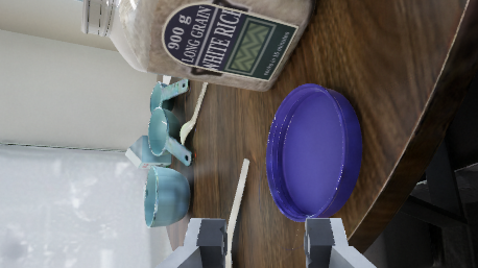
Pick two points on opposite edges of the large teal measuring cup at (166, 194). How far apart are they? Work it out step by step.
True size ≈ 8.4 cm
Edges: (166, 168), (166, 226)
Size in pixels = 226 − 168 = 58 px
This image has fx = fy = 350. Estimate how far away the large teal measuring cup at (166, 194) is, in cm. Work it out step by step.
Distance from the camera = focal length × true size / size in pixels = 350 × 8.4 / 58 = 50.7 cm
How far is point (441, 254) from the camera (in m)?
1.305
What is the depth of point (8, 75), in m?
1.622
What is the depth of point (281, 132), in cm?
27.9
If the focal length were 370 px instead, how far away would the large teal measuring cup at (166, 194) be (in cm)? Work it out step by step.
Distance from the camera = focal length × true size / size in pixels = 370 × 8.4 / 58 = 53.6 cm
